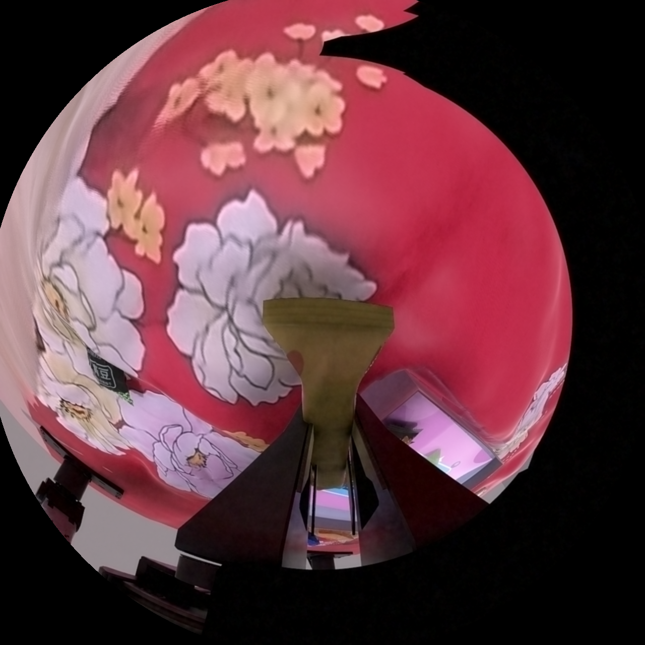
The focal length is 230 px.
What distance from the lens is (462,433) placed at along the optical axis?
20.7cm

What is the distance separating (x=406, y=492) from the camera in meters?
0.038

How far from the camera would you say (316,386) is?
0.219ft

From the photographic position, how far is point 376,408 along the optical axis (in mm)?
147

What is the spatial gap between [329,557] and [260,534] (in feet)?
2.255

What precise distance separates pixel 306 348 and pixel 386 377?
0.108m

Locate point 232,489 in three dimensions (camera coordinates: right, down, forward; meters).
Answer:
(-0.020, 0.037, 0.039)

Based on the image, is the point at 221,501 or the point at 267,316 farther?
the point at 267,316

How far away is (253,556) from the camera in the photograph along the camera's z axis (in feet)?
0.076

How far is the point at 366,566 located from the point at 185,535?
39 mm

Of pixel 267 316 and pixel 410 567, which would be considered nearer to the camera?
pixel 410 567

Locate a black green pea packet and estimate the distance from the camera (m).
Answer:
[107,375], 0.110 m

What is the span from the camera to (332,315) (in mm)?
71

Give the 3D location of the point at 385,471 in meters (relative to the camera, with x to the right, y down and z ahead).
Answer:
(0.015, 0.036, 0.047)

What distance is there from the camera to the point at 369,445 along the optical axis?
6.0cm

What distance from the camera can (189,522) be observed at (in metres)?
0.027

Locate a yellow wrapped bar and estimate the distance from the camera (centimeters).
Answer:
(337, 350), 7.1 centimeters
